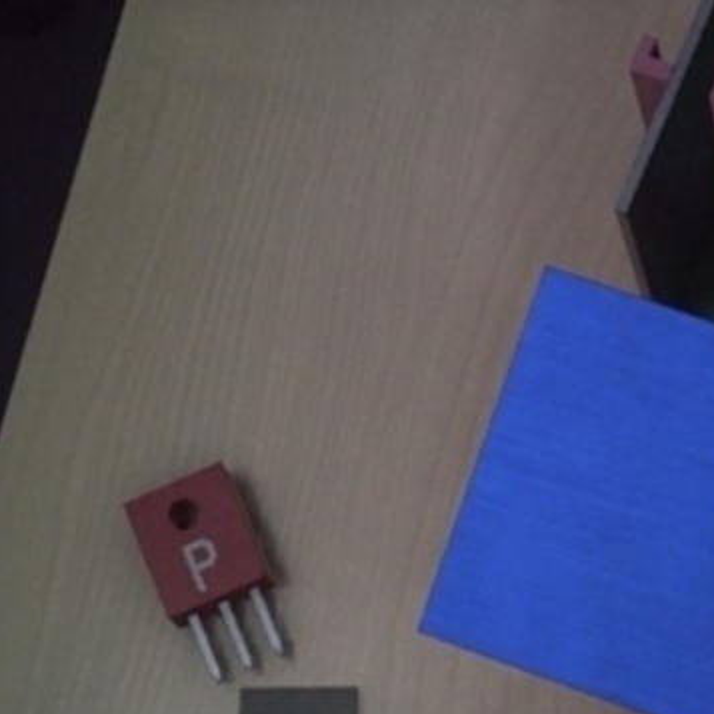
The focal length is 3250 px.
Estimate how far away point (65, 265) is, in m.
0.823
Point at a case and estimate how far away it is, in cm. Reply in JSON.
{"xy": [695, 497], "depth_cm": 64.4}
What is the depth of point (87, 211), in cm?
82.6
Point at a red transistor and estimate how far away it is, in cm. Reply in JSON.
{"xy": [211, 581], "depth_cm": 78.3}
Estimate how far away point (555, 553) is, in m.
0.647
